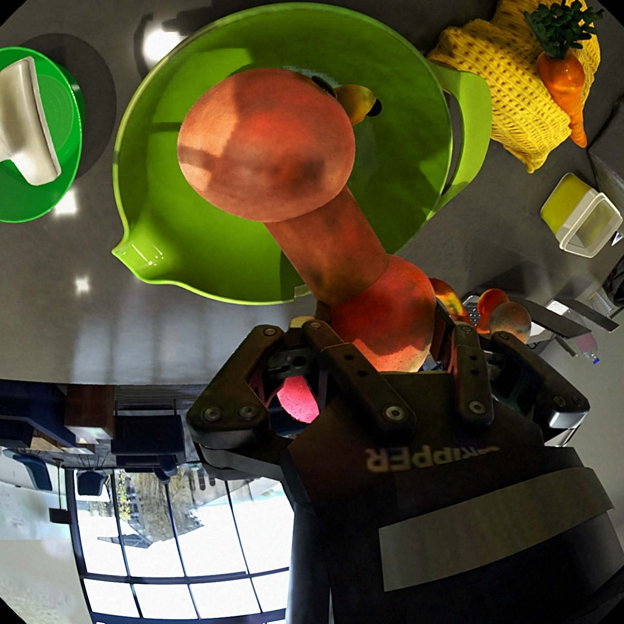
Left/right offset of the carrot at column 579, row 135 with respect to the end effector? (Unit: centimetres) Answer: 20.4 centimetres to the right.
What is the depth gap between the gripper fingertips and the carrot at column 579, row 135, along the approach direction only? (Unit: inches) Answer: 2.3 inches.
